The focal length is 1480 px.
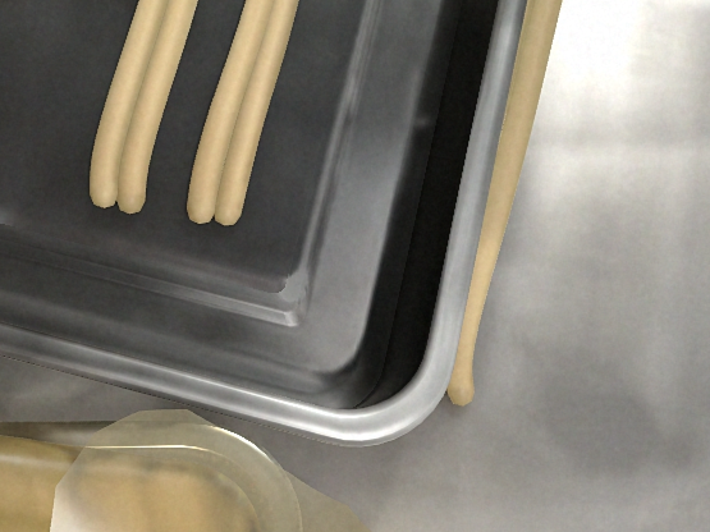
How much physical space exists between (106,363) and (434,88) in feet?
0.595

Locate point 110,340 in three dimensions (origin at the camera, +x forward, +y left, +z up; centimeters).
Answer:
(53.6, 8.9, -2.7)

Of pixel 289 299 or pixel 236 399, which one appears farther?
pixel 289 299

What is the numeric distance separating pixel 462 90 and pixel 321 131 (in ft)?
0.186

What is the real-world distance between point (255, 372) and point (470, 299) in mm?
85

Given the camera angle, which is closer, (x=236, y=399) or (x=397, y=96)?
(x=236, y=399)

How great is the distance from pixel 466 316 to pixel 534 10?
134 millimetres

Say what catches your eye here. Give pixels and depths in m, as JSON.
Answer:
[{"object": "folded dough strand", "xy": [164, 1], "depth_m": 0.569}]

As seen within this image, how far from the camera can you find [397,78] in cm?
58.7

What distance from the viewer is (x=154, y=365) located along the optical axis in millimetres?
494

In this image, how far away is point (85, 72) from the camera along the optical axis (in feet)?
1.847

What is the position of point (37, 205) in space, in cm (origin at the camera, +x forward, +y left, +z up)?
(54.4, 11.7, 2.2)

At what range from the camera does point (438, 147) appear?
56.8cm

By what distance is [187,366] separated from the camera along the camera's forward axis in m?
0.538

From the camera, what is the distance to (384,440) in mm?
500

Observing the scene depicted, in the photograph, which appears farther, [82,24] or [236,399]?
[82,24]

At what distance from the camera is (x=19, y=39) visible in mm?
563

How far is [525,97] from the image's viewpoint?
0.584 metres
